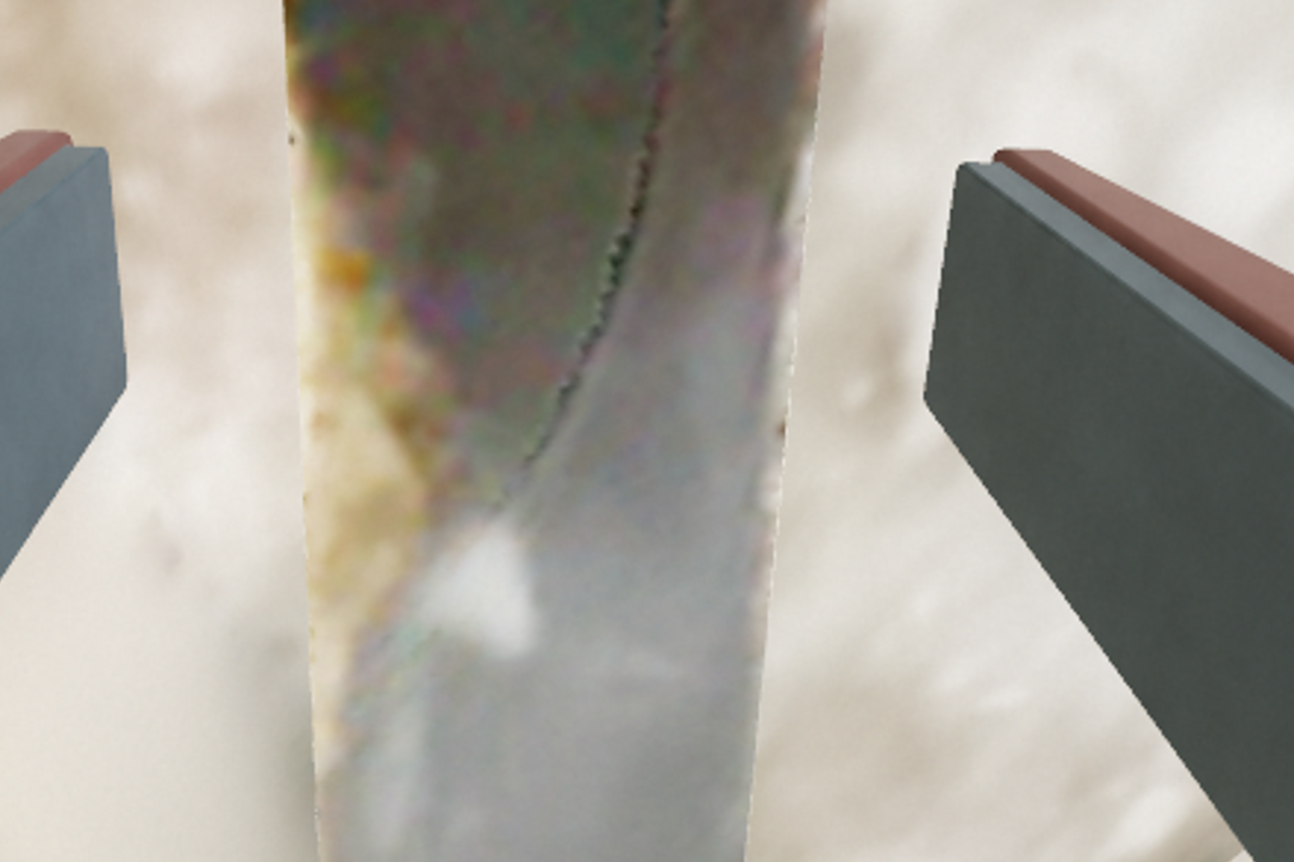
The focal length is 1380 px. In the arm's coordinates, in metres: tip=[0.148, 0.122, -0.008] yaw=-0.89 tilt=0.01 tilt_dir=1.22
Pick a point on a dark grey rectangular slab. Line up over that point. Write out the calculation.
Dark grey rectangular slab: pixel (616, 183)
Spot straight below the gripper: (524, 210)
Offset right in the picture ≈ 0.008 m
Offset up in the picture ≈ 0.003 m
Picture right, in the arm's axes = (cos(yaw), sin(yaw)) = (cos(-0.89), sin(-0.89)) = (0.629, -0.777)
Picture up, in the arm's axes = (-sin(yaw), cos(yaw)) = (0.777, 0.629)
Move = offset right × picture right + offset up × picture up = 0.008 × (0.629, -0.777) + 0.003 × (0.777, 0.629) = (0.007, -0.004) m
Goal = tip + move = (0.148, 0.122) + (0.007, -0.004) = (0.155, 0.118) m
Distance to move = √(0.007² + (-0.004)²) = 0.008 m
Already lined up (within 0.02 m)? 0.008 < 0.02, so yes
